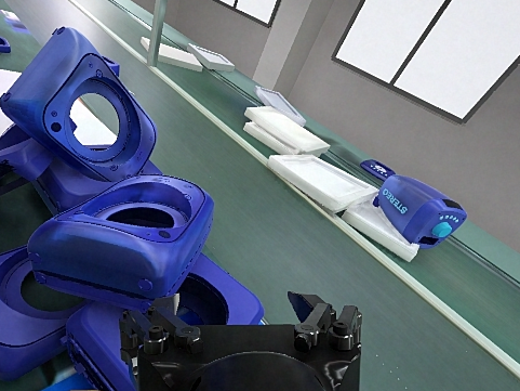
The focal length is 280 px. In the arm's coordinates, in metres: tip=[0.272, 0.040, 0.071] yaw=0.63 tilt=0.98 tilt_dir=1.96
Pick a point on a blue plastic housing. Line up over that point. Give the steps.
Blue plastic housing: pixel (145, 261)
Where the gripper would land: (192, 360)
Gap right in the image ≈ -0.076 m
Gap up in the image ≈ 0.052 m
Image right, in the arm's axes = (cos(yaw), sin(yaw)) = (cos(0.63), sin(0.63)) = (0.808, 0.589)
Image up, in the arm's axes = (-sin(yaw), cos(yaw)) = (-0.589, 0.808)
Move = gap right × image right + gap up × image up = -0.076 × (0.808, 0.589) + 0.052 × (-0.589, 0.808) = (-0.092, -0.003) m
Goal = tip + move = (0.272, 0.040) + (-0.092, -0.003) = (0.180, 0.037) m
Length of the move = √((-0.092)² + (-0.003)²) = 0.092 m
Lined up already (within 0.02 m)? 0.092 ≥ 0.02, so no
